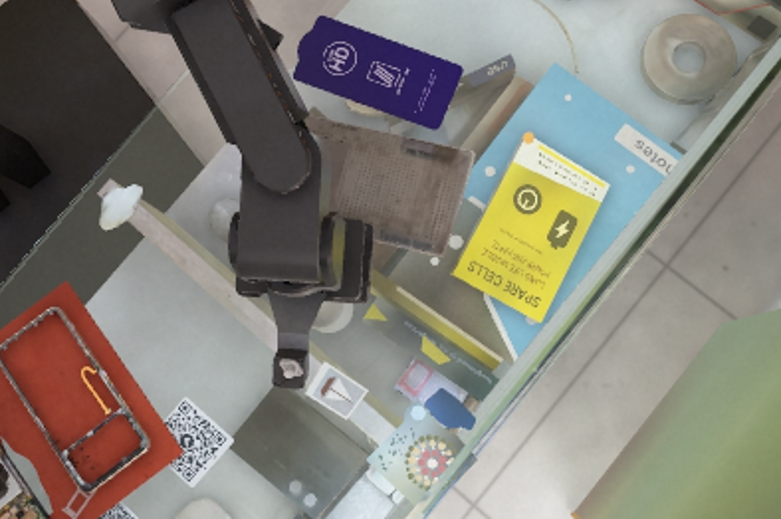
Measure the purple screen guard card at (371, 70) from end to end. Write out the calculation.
True size ~ 16.3 cm
Endpoints: (299, 44), (451, 99)
Size in the image = sqrt((451 - 299)**2 + (99 - 44)**2) = 162 px
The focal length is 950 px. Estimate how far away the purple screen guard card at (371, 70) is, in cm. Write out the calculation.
Distance = focal length * true size / size in the image = 950 * 16.3 / 162 = 95.6 cm
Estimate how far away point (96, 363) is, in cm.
90.5
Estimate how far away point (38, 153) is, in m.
1.790
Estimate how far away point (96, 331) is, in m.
0.920
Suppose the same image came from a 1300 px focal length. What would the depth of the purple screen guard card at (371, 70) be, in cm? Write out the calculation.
Distance = focal length * true size / size in the image = 1300 * 16.3 / 162 = 130.8 cm
